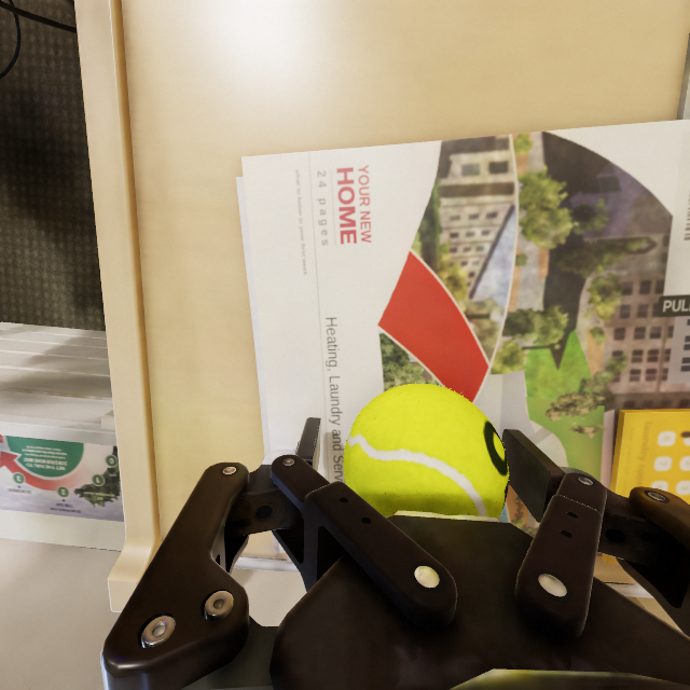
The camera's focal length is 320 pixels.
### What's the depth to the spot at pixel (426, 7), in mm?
140 mm

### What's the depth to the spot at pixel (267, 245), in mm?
158 mm

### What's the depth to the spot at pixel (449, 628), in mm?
60 mm

